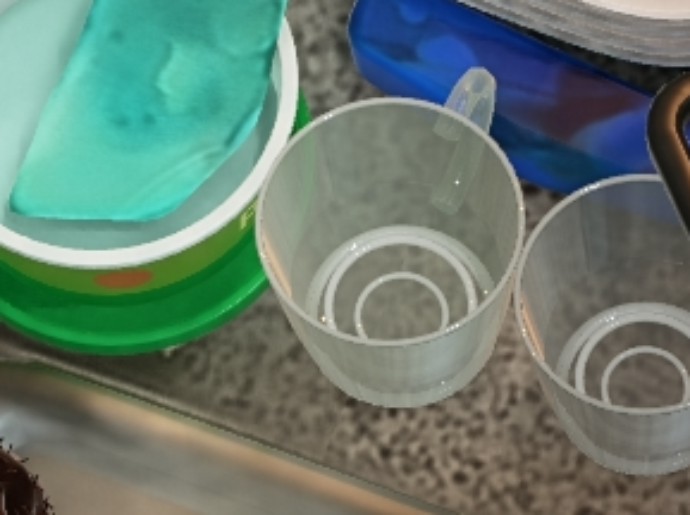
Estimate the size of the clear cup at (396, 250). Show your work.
True span ≈ 9.9 cm
Opposite edges: (359, 100), (435, 402)
Span in pixels = √((435 - 359)² + (402 - 100)²) = 311 px
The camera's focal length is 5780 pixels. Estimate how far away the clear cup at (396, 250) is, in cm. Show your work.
Depth = focal length · true span / span in pixels = 5780 · 9.9 / 311 = 184.0 cm
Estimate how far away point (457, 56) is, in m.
1.783
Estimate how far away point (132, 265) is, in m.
1.745
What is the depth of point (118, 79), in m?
1.756
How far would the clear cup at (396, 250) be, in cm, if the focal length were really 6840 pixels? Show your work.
Depth = focal length · true span / span in pixels = 6840 · 9.9 / 311 = 217.7 cm
